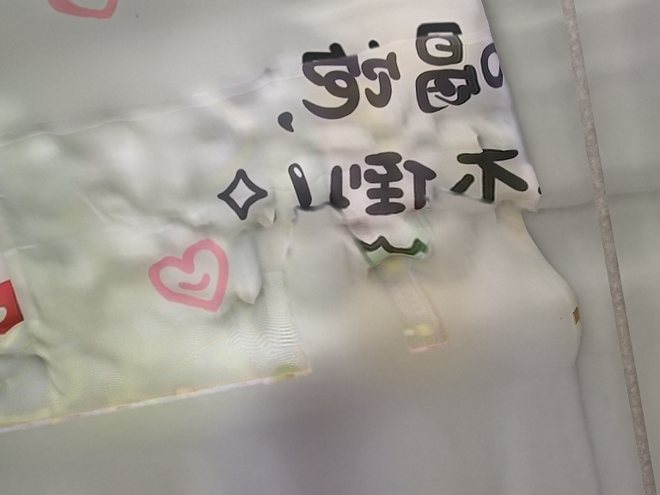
The distance between the lens and the surface at <529, 372> is 4.07 meters.
Seen from the camera, the surface at <304, 134> lies at a depth of 3.91 meters.
The surface at <217, 365> lies at a distance from the surface at <304, 134> of about 0.38 meters.
The distance between the camera and the surface at <241, 143> comes out to 3.90 meters.
The distance between the lens and the surface at <260, 450> is 4.11 meters.
The camera depth at the surface at <425, 455> is 4.13 meters.
As far as I can tell, the surface at <217, 365> is 4.04 meters from the camera.
